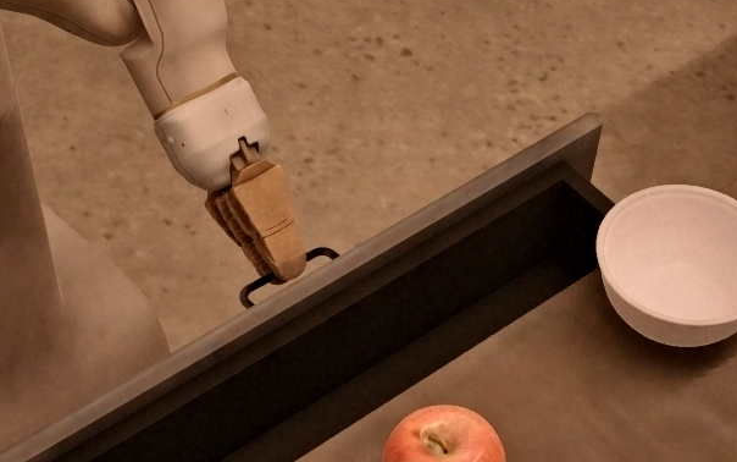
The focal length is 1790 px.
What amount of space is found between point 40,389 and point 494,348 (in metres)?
0.83

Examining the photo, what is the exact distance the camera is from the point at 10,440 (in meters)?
1.95

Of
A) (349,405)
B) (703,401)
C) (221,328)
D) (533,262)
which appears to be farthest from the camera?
(533,262)

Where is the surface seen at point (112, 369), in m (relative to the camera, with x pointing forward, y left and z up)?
(2.027, 0.290, -0.157)

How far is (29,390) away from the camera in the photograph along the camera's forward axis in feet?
6.39

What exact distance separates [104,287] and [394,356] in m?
0.60

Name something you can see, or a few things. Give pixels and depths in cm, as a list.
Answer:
- white bowl [687,282]: 128.7 cm

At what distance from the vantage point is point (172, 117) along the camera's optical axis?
1.45 metres

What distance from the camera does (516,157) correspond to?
60.89 inches

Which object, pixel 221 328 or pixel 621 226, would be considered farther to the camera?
pixel 221 328

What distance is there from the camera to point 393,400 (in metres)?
1.23

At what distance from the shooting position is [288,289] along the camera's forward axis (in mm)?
1447

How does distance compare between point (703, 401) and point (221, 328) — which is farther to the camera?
point (221, 328)

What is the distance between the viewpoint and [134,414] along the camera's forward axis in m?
1.38

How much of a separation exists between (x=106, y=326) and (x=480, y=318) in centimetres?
60.0

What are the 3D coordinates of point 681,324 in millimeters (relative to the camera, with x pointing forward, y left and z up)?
(1191, -209, -62)

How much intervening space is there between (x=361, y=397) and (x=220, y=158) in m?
0.24

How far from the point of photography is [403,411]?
1225 mm
